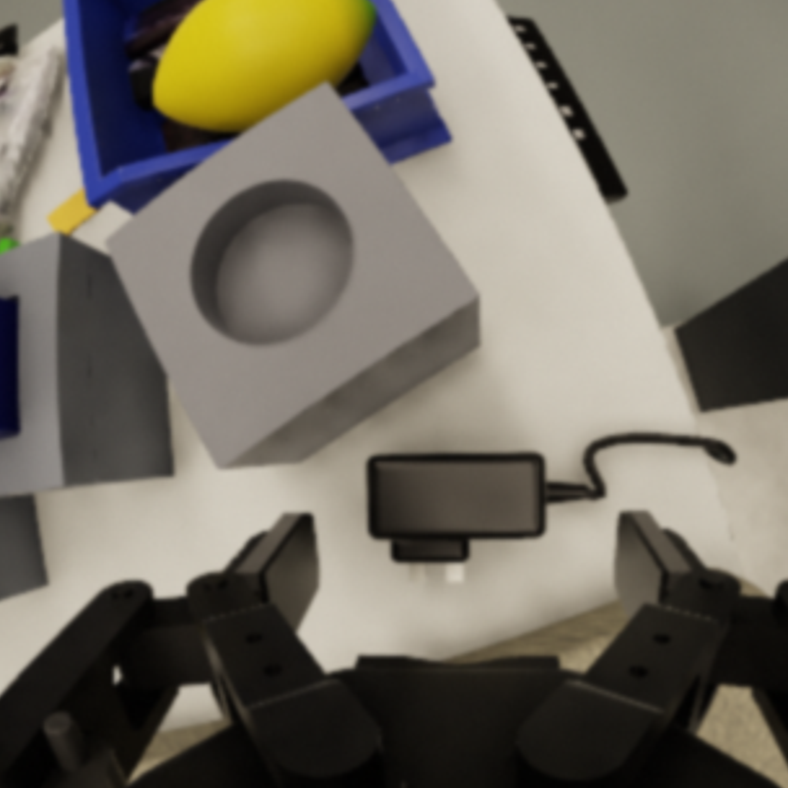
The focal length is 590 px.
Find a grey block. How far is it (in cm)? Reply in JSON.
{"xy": [265, 286], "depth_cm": 18.1}
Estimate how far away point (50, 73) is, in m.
0.230
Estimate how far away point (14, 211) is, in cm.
24.6
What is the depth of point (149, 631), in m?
0.096
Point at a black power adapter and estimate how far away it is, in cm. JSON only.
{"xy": [519, 488], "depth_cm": 19.0}
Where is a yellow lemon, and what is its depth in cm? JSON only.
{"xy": [263, 42], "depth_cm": 16.3}
